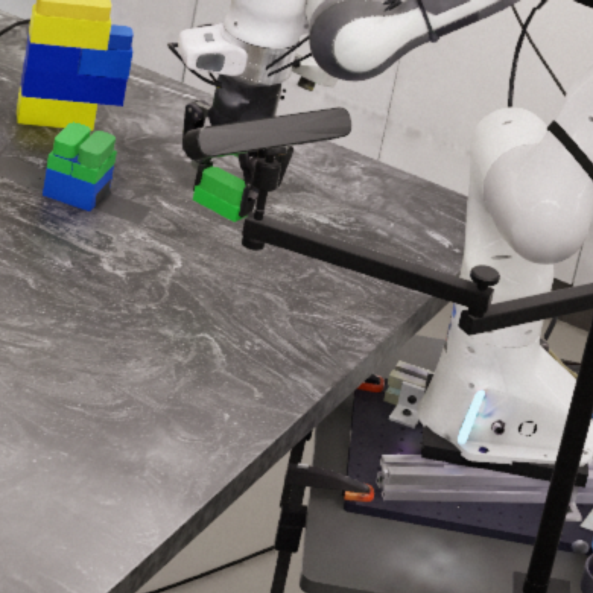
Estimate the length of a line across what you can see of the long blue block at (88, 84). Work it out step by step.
True span: about 13.0 cm
Edges: (21, 78), (125, 88)
Span in pixels = sqrt((125 - 21)^2 + (88 - 78)^2) = 104 px
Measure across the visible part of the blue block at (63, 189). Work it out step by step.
True span: about 7.1 cm
Edges: (42, 191), (100, 188)
Span in pixels = sqrt((100 - 42)^2 + (191 - 188)^2) = 58 px
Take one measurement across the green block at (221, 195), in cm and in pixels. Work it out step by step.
True span: about 4.8 cm
Edges: (214, 211), (232, 174)
Span in pixels = sqrt((232 - 214)^2 + (211 - 174)^2) = 41 px
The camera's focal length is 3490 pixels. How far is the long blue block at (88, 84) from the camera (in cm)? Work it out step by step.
Distance from the camera = focal length * true span / span in pixels = 3490 * 13.0 / 104 = 436.2 cm
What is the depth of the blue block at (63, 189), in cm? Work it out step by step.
Distance from the camera = focal length * true span / span in pixels = 3490 * 7.1 / 58 = 427.2 cm
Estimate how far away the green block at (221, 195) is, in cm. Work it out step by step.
Distance from the camera = focal length * true span / span in pixels = 3490 * 4.8 / 41 = 408.6 cm
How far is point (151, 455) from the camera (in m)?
3.779
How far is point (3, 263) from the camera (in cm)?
405.9
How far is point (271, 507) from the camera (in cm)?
551.0
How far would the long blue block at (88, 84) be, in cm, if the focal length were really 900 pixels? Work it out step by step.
Distance from the camera = focal length * true span / span in pixels = 900 * 13.0 / 104 = 112.5 cm
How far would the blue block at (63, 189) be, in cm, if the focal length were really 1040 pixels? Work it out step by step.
Distance from the camera = focal length * true span / span in pixels = 1040 * 7.1 / 58 = 127.3 cm
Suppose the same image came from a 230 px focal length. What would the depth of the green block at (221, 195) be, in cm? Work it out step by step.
Distance from the camera = focal length * true span / span in pixels = 230 * 4.8 / 41 = 26.9 cm
